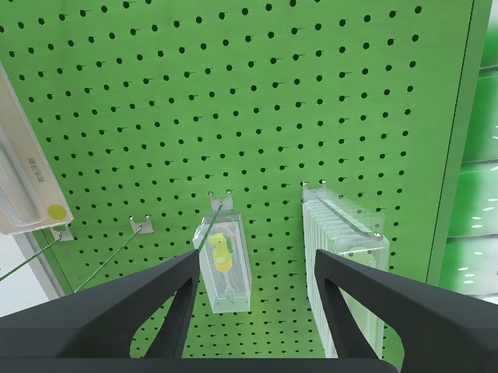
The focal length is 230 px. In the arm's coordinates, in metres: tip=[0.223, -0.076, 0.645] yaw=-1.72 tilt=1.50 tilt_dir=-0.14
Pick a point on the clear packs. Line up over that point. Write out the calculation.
Clear packs: pixel (227, 207)
Going straight down, the gripper lands: below the image
Error right in the image ≈ -0.040 m
Error up in the image ≈ 0.188 m
Image right, in the arm's axes = (cos(yaw), sin(yaw)) = (cos(-1.72), sin(-1.72)) = (-0.149, -0.989)
Image up, in the arm's axes = (-sin(yaw), cos(yaw)) = (0.989, -0.149)
Move = error right · image right + error up · image up = -0.040 · (-0.149, -0.989) + 0.188 · (0.989, -0.149) = (0.192, 0.012) m
New position = tip + move = (0.223, -0.076) + (0.192, 0.012) = (0.415, -0.064) m
Length of the move = √(0.192² + 0.012²) = 0.192 m
Already lined up (within 0.02 m)? 0.192 ≥ 0.02, so no
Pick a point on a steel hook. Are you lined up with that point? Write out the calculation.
Steel hook: pixel (142, 225)
Going straight down, the gripper lands: below the image
Error right in the image ≈ -0.171 m
Error up in the image ≈ 0.200 m
Image right, in the arm's axes = (cos(yaw), sin(yaw)) = (cos(-1.72), sin(-1.72)) = (-0.149, -0.989)
Image up, in the arm's axes = (-sin(yaw), cos(yaw)) = (0.989, -0.149)
Move = error right · image right + error up · image up = -0.171 · (-0.149, -0.989) + 0.200 · (0.989, -0.149) = (0.223, 0.139) m
New position = tip + move = (0.223, -0.076) + (0.223, 0.139) = (0.446, 0.063) m
Length of the move = √(0.223² + 0.139²) = 0.263 m
Lined up (within 0.02 m)? 0.263 ≥ 0.02, so no
